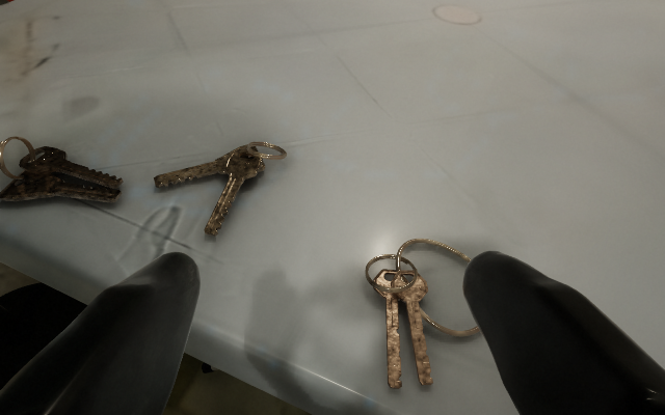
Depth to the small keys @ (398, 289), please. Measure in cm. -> About 16.1 cm
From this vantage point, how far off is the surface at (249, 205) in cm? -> About 20.0 cm
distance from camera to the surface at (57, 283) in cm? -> About 19.5 cm
